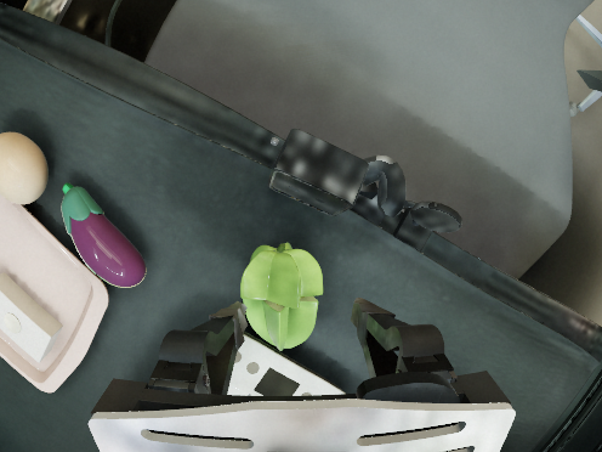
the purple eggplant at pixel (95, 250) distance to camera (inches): 8.0
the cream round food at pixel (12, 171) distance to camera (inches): 7.0
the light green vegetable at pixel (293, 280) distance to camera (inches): 8.0
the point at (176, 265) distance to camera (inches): 9.6
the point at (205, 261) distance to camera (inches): 9.6
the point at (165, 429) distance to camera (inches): 3.8
